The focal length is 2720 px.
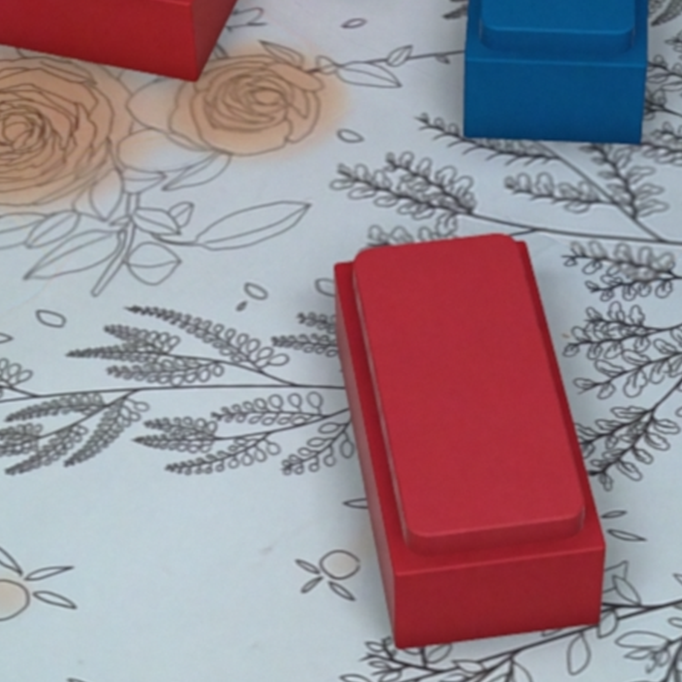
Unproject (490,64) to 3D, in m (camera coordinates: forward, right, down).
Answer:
(0.471, 0.026, -0.048)

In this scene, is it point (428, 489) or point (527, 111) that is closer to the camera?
point (428, 489)

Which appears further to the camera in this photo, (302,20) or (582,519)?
(302,20)

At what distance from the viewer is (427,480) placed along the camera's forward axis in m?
0.402

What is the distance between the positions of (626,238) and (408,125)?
0.047 metres

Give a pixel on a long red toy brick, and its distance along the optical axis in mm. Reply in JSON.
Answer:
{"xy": [484, 428], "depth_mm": 408}

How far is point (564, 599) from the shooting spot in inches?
16.03

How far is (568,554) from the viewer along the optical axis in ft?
1.310

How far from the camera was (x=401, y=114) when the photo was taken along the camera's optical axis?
489mm

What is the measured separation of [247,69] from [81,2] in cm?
3.3

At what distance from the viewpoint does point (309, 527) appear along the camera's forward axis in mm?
427

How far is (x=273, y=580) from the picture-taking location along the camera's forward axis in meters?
0.420

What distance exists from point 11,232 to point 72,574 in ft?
0.249

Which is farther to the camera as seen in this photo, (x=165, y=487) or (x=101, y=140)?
(x=101, y=140)

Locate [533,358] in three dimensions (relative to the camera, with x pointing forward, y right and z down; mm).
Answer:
(417, 30, 3)

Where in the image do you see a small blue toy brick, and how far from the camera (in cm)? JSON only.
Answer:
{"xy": [579, 2], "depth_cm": 47.1}

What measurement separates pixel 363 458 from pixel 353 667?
0.035m

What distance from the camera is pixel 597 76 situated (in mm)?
471

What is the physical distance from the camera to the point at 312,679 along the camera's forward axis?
1.339ft
